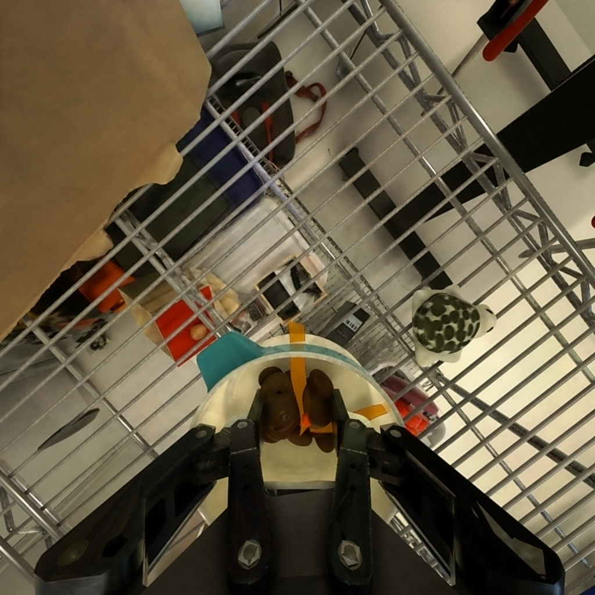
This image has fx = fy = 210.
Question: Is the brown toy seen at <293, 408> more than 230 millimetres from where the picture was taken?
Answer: No

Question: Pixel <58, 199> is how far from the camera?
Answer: Approx. 149 millimetres

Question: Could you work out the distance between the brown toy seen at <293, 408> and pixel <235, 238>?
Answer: Approx. 531 millimetres

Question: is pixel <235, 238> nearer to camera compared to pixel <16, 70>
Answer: No

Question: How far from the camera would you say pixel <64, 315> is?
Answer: Approx. 704 millimetres

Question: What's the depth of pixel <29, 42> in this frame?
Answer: Approx. 104 millimetres

